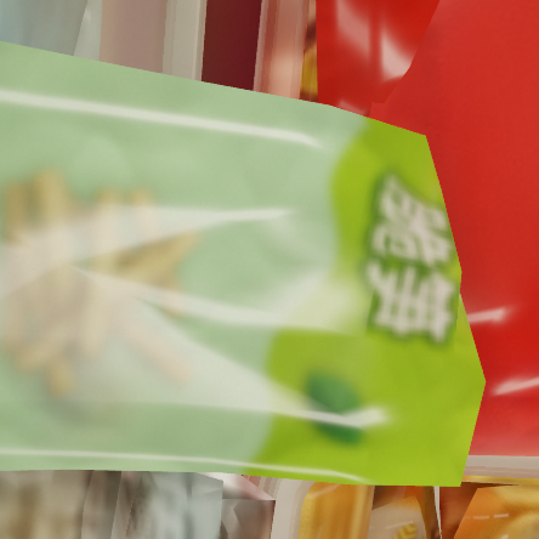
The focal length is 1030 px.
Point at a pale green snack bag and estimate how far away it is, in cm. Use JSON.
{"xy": [13, 233], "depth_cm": 18.0}
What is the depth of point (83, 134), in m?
0.183
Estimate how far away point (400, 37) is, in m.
0.268
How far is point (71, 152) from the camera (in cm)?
18.2
